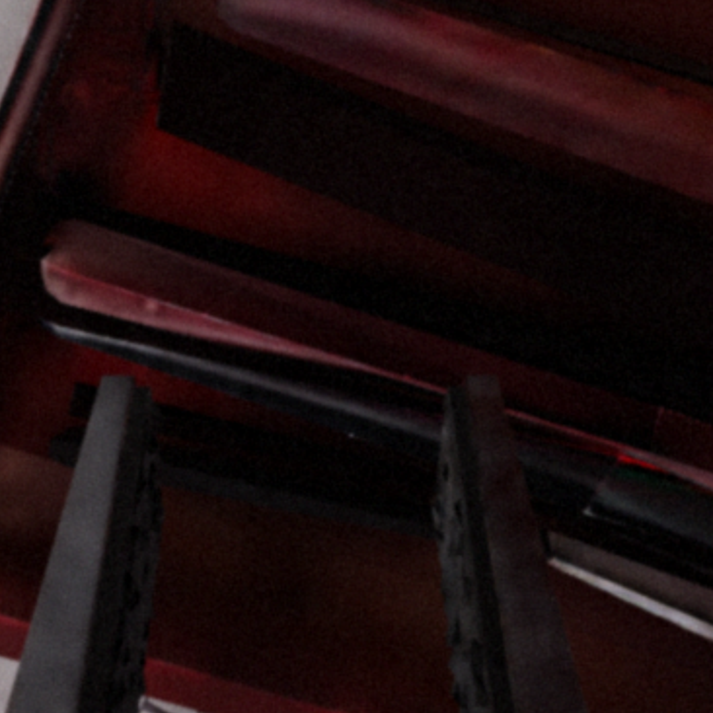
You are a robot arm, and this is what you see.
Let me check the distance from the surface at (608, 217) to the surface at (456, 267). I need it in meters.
0.035
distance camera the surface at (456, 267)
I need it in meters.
0.279
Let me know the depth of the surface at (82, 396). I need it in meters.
0.278
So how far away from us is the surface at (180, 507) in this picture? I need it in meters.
0.298
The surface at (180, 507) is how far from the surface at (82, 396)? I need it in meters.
0.038
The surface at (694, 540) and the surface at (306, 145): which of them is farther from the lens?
surface at (694, 540)
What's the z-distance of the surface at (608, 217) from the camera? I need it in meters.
0.262
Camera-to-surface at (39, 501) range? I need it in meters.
0.283
